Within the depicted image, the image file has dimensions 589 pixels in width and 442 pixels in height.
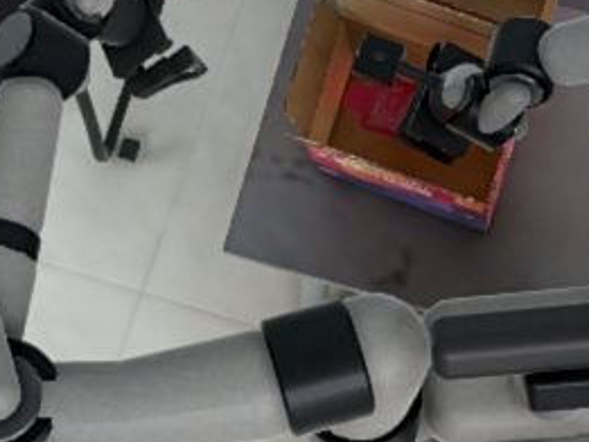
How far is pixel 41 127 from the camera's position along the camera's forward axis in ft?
3.04

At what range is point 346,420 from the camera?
2.790ft

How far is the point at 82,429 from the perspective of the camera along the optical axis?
833mm

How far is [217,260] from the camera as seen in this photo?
7.352 feet

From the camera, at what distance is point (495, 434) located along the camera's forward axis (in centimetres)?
91.6

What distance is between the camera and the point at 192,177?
2.29 meters

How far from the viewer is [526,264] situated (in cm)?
140.5

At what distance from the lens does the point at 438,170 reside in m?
1.44

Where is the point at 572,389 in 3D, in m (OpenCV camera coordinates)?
(0.179, 0.109, 0.781)

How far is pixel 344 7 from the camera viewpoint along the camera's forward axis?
4.378ft

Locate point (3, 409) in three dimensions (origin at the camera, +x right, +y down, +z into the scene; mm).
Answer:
(-196, 127, 815)
